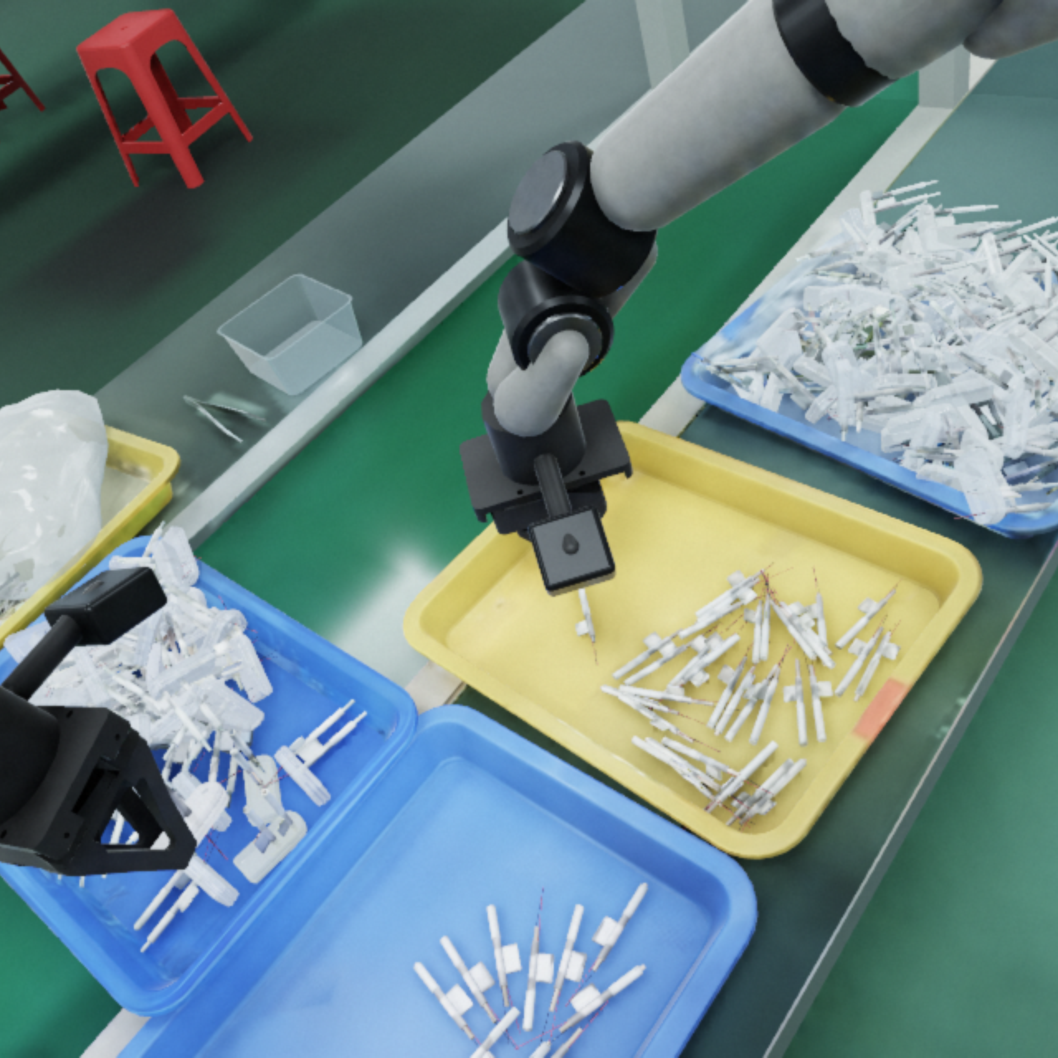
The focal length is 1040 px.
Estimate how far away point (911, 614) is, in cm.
68.2
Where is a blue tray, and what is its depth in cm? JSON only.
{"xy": [511, 805], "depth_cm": 66.6}
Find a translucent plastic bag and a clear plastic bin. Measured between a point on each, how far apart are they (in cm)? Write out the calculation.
Translucent plastic bag: at (4, 488), depth: about 90.9 cm
Clear plastic bin: at (306, 314), depth: about 114.6 cm
Difference across the image: about 29.4 cm
Depth difference = 114.6 - 90.9 = 23.7 cm
Straight-line distance = sqrt(difference across the image^2 + depth difference^2) = sqrt(29.4^2 + 23.7^2) = 37.8 cm
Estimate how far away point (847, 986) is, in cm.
122.7
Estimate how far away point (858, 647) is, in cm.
67.3
